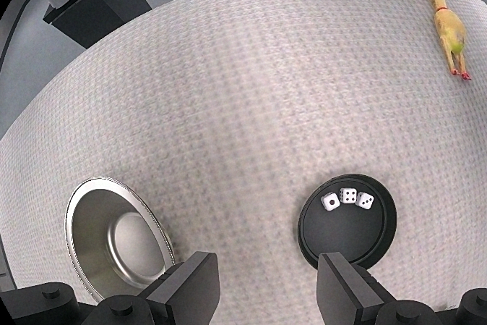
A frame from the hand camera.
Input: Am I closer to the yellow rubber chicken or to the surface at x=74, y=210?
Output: surface at x=74, y=210
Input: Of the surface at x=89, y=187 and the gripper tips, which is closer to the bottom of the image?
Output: the gripper tips
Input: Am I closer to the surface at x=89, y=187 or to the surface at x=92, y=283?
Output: surface at x=89, y=187
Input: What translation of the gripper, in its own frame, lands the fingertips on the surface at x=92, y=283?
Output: 0.165 m to the left; 0.068 m down; 0.060 m forward
